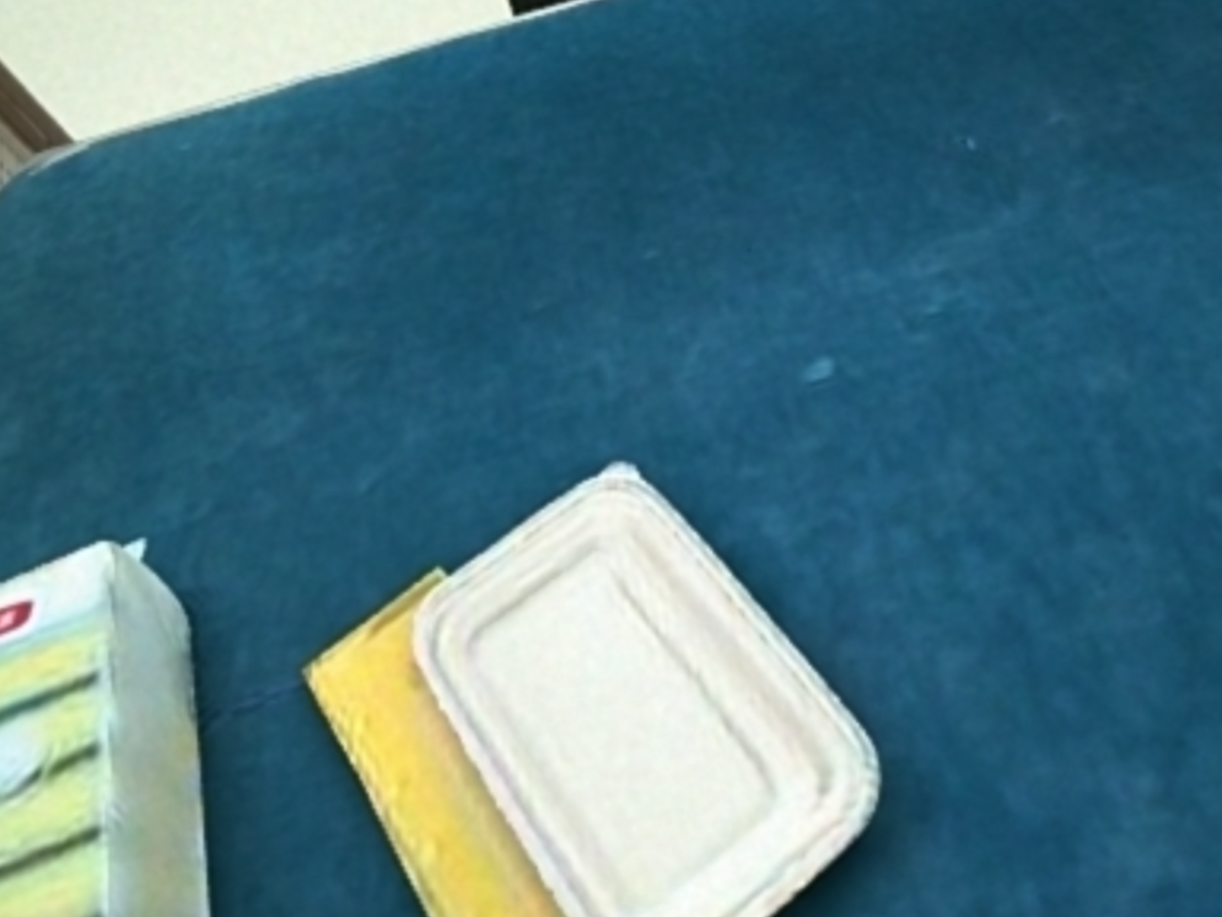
How wide is the white rectangular container at x=666, y=813, in m? Leave out the unit. 0.128
The white rectangular container at x=666, y=813: how long, in m? Leave out the unit. 0.188
